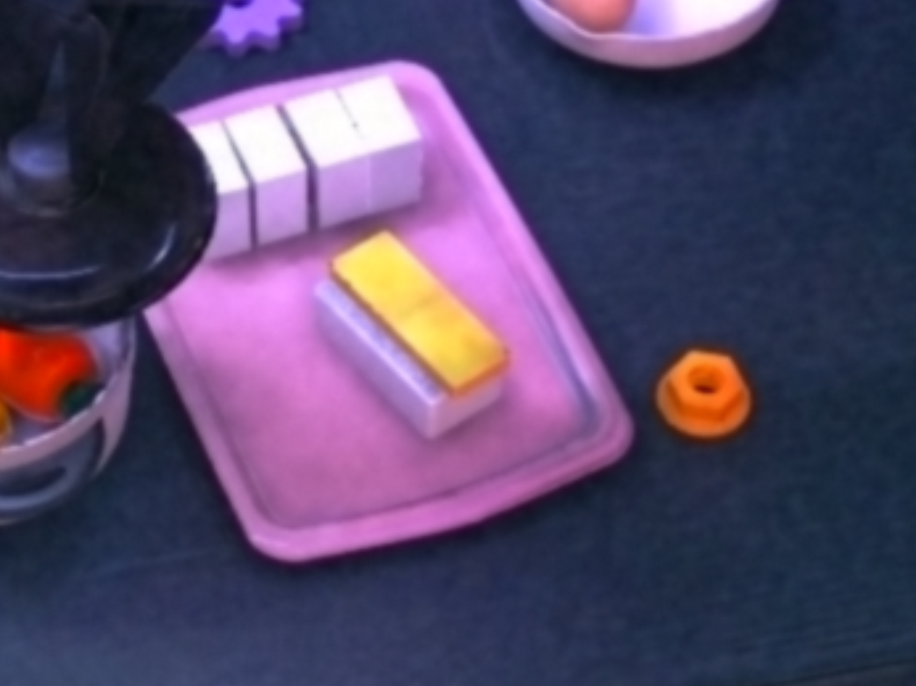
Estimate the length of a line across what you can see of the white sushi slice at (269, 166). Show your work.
True size ~ 5.0 cm
Opposite edges: (255, 111), (288, 237)
Size in pixels = sqrt((288 - 255)**2 + (237 - 111)**2) = 130 px
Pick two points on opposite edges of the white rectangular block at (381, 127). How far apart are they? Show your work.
True size ~ 5.1 cm
Opposite edges: (368, 79), (404, 205)
Size in pixels = sqrt((404 - 368)**2 + (205 - 79)**2) = 131 px
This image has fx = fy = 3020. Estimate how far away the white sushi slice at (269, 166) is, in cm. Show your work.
Depth = focal length * true size / size in pixels = 3020 * 5.0 / 130 = 116.2 cm
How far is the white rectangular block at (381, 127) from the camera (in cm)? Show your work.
Depth = focal length * true size / size in pixels = 3020 * 5.1 / 131 = 117.6 cm
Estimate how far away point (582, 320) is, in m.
1.145
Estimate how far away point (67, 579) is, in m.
1.065
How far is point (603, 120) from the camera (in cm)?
121.5
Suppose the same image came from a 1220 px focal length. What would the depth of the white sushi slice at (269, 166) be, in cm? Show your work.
Depth = focal length * true size / size in pixels = 1220 * 5.0 / 130 = 46.9 cm
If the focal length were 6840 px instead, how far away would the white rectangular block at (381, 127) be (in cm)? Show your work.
Depth = focal length * true size / size in pixels = 6840 * 5.1 / 131 = 266.3 cm
